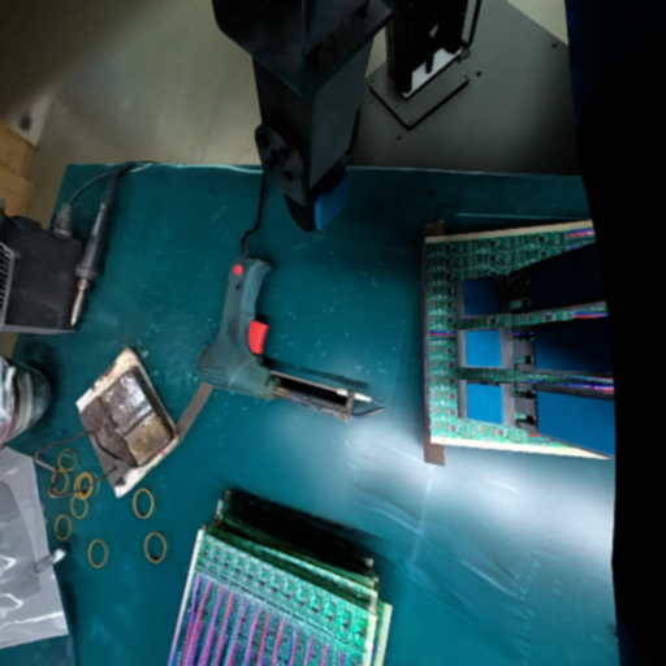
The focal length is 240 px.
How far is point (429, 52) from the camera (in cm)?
50.5
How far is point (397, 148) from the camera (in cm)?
60.1
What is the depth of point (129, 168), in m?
0.370
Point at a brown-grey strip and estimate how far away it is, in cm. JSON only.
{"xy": [200, 394], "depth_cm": 28.7}
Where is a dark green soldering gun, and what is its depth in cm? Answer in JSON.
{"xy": [226, 353], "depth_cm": 24.5}
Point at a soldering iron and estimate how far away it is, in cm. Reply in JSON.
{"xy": [96, 234], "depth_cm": 34.8}
